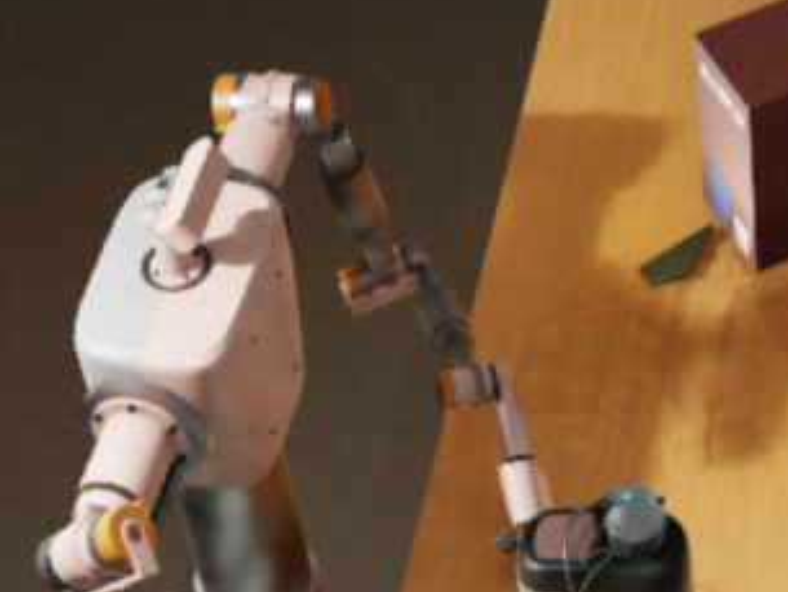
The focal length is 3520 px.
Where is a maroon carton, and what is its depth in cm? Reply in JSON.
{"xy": [766, 58], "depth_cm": 494.0}
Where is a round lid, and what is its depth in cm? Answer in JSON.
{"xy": [642, 533], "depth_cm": 447.3}
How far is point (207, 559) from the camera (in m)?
4.84
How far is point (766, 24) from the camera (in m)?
4.98
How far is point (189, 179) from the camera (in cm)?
430.9
